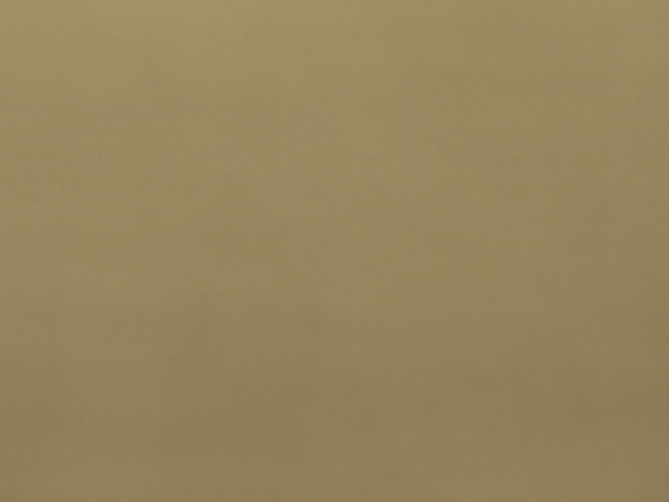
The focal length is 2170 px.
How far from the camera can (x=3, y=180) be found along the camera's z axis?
64 mm

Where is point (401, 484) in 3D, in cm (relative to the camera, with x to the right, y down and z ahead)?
(0.2, 0.7, 7.0)

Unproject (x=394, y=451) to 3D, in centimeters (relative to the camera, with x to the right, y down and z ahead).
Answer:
(0.2, 0.6, 7.0)

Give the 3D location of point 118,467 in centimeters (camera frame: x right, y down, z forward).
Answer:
(-0.7, 0.7, 6.9)

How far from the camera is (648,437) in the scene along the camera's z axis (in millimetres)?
71

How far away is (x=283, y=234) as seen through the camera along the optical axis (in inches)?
2.59

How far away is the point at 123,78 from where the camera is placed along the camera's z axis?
0.063 meters

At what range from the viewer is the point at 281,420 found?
69mm

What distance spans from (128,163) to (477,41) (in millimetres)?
11

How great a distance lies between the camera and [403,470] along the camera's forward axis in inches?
2.76

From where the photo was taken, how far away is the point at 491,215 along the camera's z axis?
0.066 m

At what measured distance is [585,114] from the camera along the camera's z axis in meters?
0.065

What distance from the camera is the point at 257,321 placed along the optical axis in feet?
0.220

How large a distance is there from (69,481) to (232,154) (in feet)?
0.041

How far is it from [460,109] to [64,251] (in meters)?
0.013
